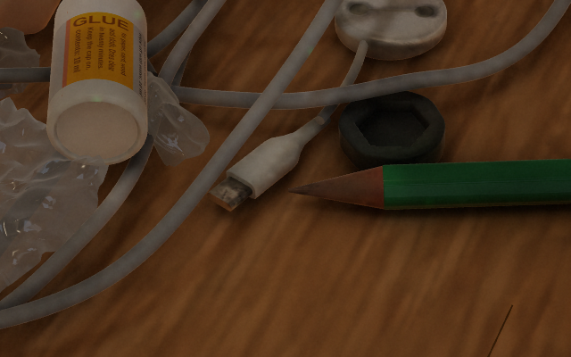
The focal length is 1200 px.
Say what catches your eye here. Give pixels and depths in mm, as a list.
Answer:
- clear wrapper (175,134): 300 mm
- small glue bottle (116,121): 278 mm
- green pencil (421,179): 284 mm

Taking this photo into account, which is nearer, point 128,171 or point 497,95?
point 128,171

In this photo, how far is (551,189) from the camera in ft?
0.926

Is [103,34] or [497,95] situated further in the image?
[497,95]

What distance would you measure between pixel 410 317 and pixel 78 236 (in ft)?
0.253

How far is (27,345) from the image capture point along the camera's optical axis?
26.9 centimetres

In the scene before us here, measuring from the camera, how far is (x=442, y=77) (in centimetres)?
30.5

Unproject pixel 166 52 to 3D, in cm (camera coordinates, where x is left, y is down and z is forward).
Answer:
(3.4, -3.6, 34.3)

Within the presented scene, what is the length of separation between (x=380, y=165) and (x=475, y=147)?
0.027 metres

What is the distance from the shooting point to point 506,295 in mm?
270

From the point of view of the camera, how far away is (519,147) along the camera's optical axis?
11.99 inches

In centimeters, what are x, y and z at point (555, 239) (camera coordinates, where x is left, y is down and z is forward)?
(-6.3, 1.4, 28.1)

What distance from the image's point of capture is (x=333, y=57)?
1.102ft

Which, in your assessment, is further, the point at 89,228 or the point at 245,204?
the point at 245,204

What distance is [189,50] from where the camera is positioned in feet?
1.046

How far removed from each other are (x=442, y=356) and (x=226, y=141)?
6.7 cm

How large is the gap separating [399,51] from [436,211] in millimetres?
58

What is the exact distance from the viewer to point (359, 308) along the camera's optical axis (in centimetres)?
27.0
